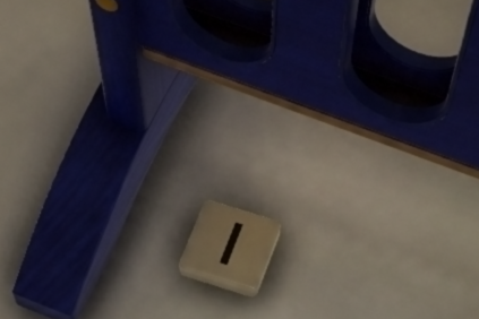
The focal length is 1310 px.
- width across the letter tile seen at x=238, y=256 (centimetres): 1.9
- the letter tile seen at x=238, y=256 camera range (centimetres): 29.8
